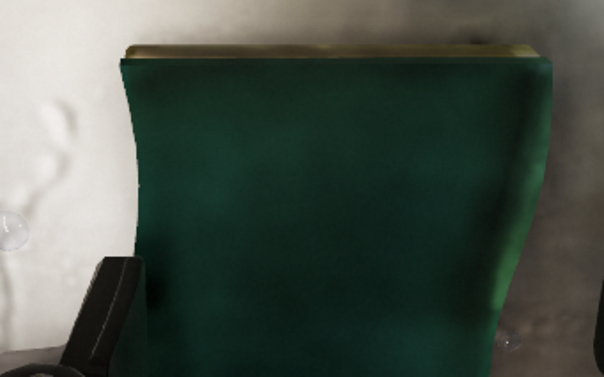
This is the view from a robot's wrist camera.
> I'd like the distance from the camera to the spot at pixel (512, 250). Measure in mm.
174mm
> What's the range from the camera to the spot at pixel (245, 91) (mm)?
155mm
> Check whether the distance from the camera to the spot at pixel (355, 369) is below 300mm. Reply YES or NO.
YES
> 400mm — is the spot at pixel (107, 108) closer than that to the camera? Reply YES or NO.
YES
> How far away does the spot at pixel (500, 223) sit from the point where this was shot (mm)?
171mm
